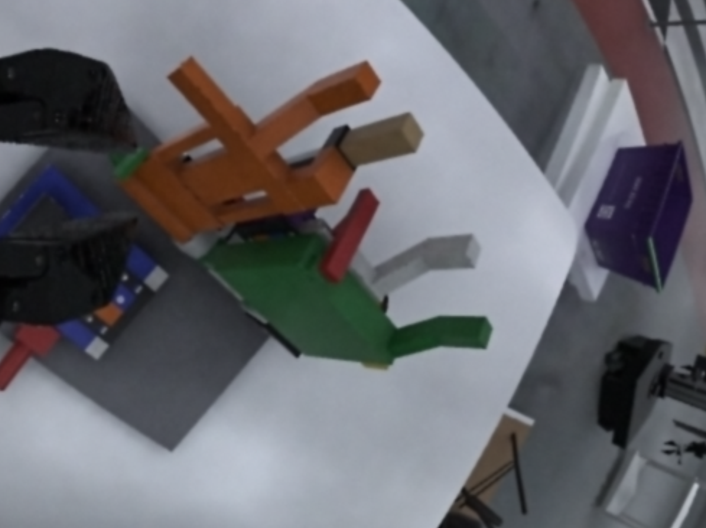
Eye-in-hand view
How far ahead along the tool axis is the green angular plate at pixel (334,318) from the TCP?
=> Estimated 2.9 inches.
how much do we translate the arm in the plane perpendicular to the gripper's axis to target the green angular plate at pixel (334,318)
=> Approximately 3.3 inches right and 2.9 inches down.
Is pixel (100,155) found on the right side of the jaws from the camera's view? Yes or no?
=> no
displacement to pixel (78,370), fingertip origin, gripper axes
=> Approximately 3.8 inches left, 5.0 inches down and 3.8 inches forward.
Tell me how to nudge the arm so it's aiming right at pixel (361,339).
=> Shift 3.9 inches right and 3.5 inches down.
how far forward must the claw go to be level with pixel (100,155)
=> Close to 4.1 inches.
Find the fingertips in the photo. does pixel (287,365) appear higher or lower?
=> In the photo, pixel (287,365) appears lower than the fingertips.
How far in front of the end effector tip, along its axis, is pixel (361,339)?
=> 3.2 inches more.
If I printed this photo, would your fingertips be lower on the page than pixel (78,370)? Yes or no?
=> No.
